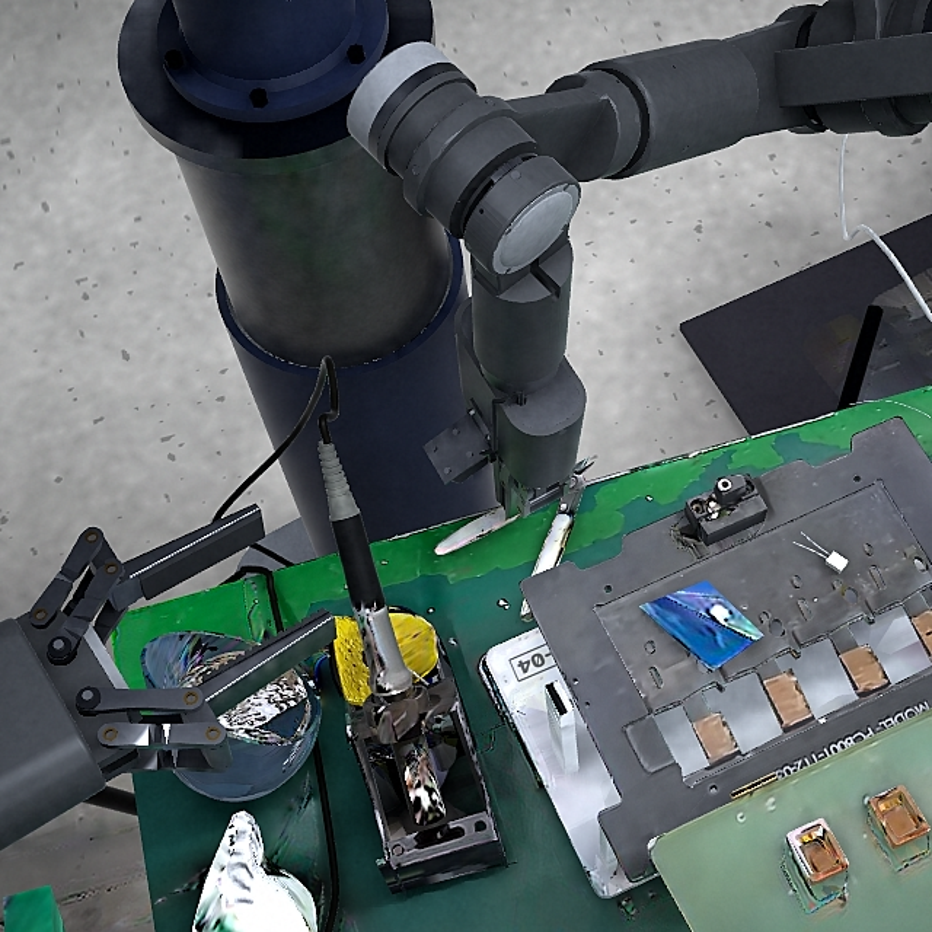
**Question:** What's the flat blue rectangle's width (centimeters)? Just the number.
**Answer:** 4.9

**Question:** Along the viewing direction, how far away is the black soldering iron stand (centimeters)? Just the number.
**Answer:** 91.1

